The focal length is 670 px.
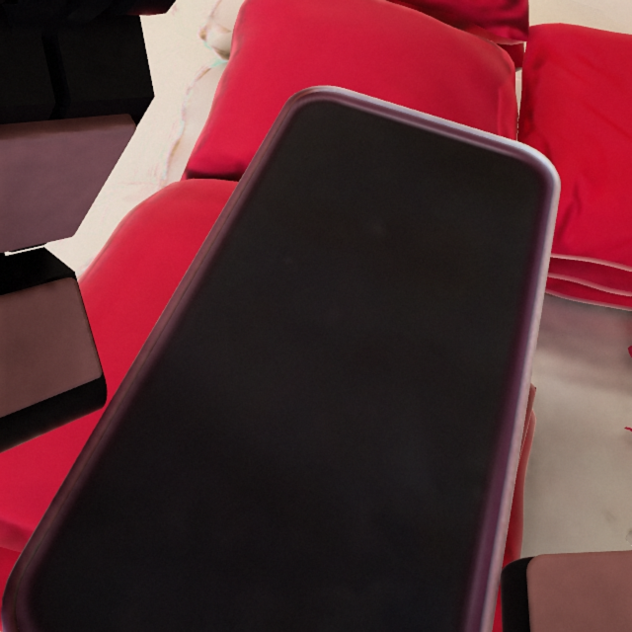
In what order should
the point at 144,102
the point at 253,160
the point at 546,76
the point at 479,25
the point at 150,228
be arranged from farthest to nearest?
the point at 479,25
the point at 546,76
the point at 150,228
the point at 253,160
the point at 144,102

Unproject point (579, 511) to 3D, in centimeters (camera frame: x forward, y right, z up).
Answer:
(36.7, 14.4, -10.6)

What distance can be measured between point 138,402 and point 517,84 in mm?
625

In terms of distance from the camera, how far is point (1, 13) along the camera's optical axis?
7.8cm

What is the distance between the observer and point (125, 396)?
12.5 centimetres

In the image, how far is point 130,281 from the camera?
10.43 inches

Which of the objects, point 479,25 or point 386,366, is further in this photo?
point 479,25

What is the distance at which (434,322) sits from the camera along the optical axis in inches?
5.63

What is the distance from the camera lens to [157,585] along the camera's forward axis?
4.20 inches

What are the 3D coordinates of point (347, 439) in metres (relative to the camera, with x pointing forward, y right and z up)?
(0.125, 0.006, -0.023)

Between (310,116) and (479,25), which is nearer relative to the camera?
(310,116)

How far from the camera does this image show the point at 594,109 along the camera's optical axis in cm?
41.0

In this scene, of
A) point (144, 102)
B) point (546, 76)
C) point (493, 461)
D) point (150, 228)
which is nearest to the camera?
point (144, 102)

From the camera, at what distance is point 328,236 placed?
6.04 inches

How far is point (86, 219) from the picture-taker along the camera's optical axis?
518mm

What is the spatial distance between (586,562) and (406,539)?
29 millimetres

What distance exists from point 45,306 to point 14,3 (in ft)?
0.170

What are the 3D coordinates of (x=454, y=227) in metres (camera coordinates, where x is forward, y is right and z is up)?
(0.160, 0.033, 0.021)

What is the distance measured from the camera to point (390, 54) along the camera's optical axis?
0.384 meters

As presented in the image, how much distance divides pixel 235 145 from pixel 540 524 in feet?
0.841

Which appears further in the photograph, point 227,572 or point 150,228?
point 150,228

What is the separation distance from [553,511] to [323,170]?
278 mm

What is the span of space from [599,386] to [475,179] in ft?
0.974
